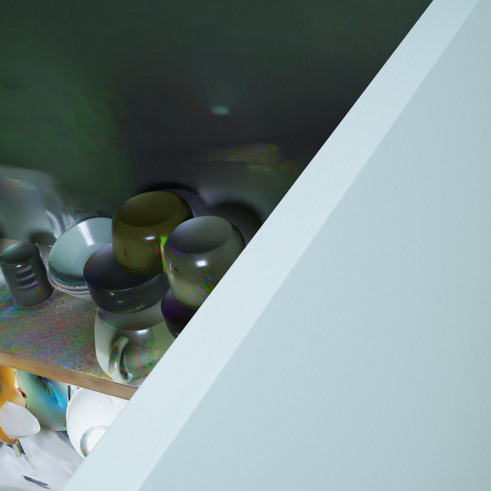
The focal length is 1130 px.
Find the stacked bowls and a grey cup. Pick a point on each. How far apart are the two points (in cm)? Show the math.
Stacked bowls: pixel (85, 293), depth ≈ 99.2 cm
Grey cup: pixel (25, 281), depth ≈ 101.2 cm
Difference in the image plane ≈ 5.7 cm
Depth difference = 101.2 - 99.2 = 2.0 cm
Straight-line distance = √(difference in the image plane² + depth difference²) = √(5.7² + 2.0²) = 6.0 cm
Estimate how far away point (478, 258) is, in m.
0.544
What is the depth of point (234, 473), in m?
0.339
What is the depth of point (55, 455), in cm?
135.9
